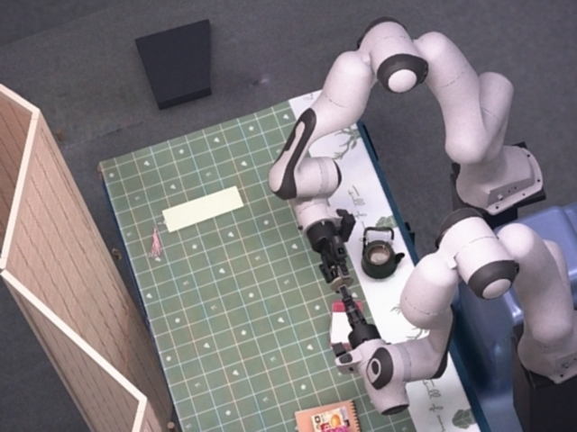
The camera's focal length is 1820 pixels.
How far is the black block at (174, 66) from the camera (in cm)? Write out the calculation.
Physical size ≈ 21.9 cm
Edge pixels: (146, 74), (211, 56)
Size in the image = √((211 - 146)² + (74 - 56)²) = 67 px
Distance = focal length · physical size / size in the image = 1820 · 21.9 / 67 = 594.9 cm
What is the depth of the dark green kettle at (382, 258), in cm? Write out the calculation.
Physical size ≈ 13.4 cm
Edge pixels: (382, 226), (382, 278)
Size in the image = 278 - 226 = 52 px
Distance = focal length · physical size / size in the image = 1820 · 13.4 / 52 = 469.0 cm
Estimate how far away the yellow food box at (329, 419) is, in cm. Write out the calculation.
Physical size ≈ 7.5 cm
Edge pixels: (313, 424), (342, 416)
Size in the image = √((342 - 313)² + (424 - 416)²) = 30 px
Distance = focal length · physical size / size in the image = 1820 · 7.5 / 30 = 455.0 cm
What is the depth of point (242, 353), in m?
4.643
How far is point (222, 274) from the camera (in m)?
4.758
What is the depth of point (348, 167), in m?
4.864
